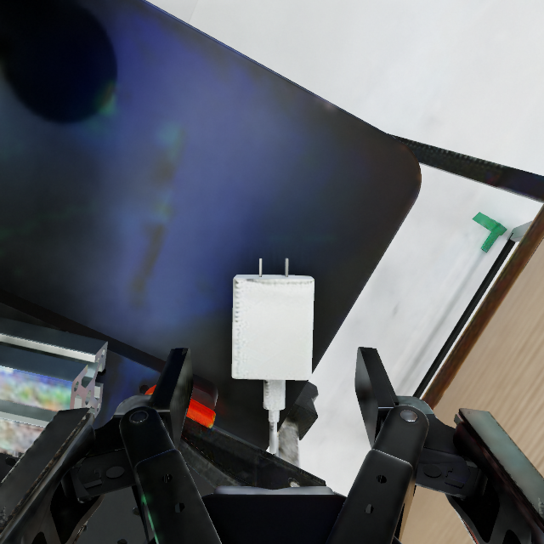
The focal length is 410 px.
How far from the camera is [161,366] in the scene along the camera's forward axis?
21.8cm

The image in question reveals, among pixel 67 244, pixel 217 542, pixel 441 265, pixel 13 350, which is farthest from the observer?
pixel 441 265

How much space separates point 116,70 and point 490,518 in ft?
0.723

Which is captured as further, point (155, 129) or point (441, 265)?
point (441, 265)

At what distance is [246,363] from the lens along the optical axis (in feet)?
0.625

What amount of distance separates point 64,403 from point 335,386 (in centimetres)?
92.3

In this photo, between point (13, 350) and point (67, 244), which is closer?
point (13, 350)

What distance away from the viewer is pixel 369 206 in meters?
0.202

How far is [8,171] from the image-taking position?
199 millimetres

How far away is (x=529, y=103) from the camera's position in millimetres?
858

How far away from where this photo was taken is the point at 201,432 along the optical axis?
21.2 cm

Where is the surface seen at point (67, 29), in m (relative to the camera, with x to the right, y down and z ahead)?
(-0.090, -0.107, 0.182)

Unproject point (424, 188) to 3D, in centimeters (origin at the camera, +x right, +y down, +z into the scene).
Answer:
(33.5, -18.4, 90.3)

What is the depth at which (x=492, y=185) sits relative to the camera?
1.900 feet

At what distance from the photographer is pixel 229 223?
204 mm

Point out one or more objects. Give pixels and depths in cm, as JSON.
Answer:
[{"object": "white charger", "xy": [260, 314], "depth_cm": 18.9}]

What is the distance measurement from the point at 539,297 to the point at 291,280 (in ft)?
0.458

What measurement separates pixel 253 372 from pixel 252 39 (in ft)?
2.675
